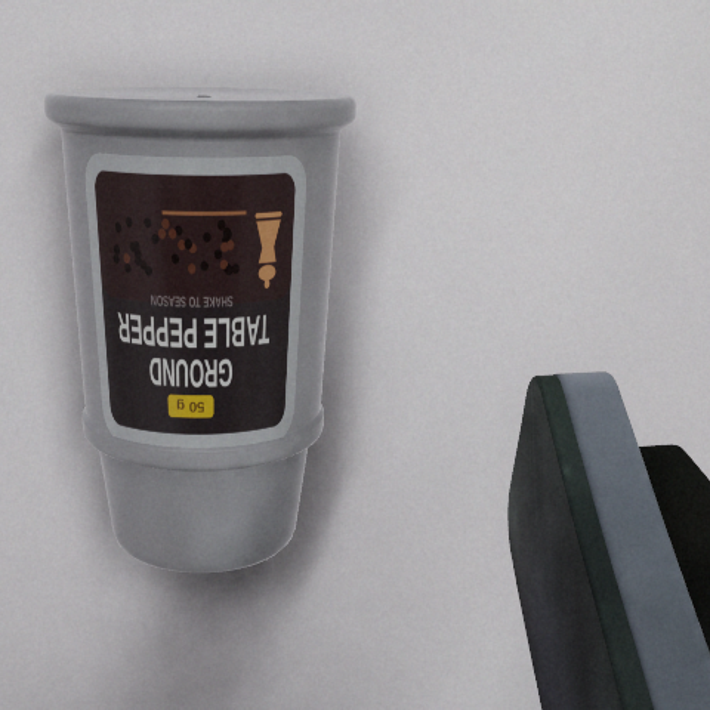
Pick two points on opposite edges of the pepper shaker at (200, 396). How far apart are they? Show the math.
Physical size ~ 7.0 cm
Endpoints: (200, 87), (200, 572)
Size in the image = 572 - 87 = 485 px
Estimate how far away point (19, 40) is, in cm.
18.2
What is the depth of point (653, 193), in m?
0.186
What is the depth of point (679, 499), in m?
0.088
